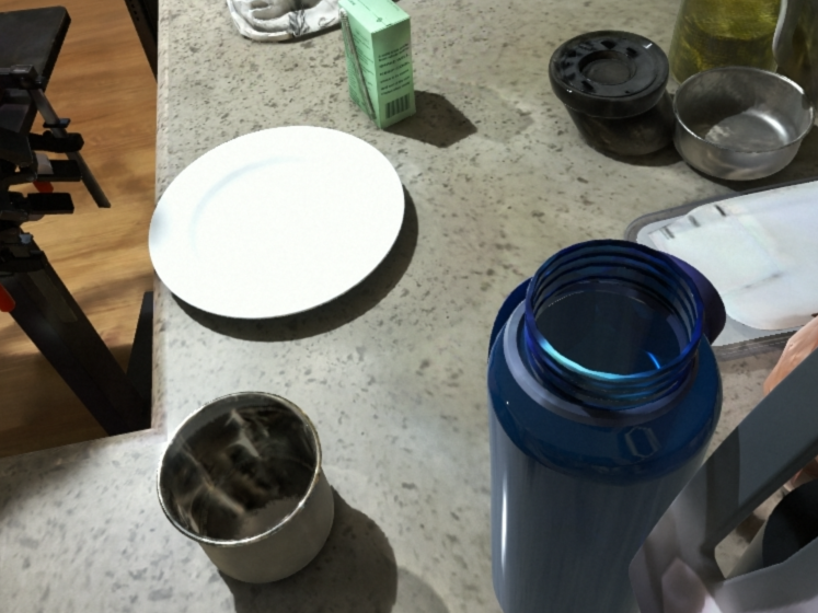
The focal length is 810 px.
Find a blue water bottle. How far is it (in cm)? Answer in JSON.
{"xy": [579, 478], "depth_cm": 29.7}
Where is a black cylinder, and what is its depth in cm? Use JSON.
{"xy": [625, 116], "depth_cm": 69.2}
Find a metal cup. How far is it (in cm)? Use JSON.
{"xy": [275, 497], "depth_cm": 55.6}
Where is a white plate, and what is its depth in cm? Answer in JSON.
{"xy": [222, 250], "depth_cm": 69.9}
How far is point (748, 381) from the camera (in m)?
0.570
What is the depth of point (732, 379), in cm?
57.2
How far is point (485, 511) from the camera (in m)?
0.534
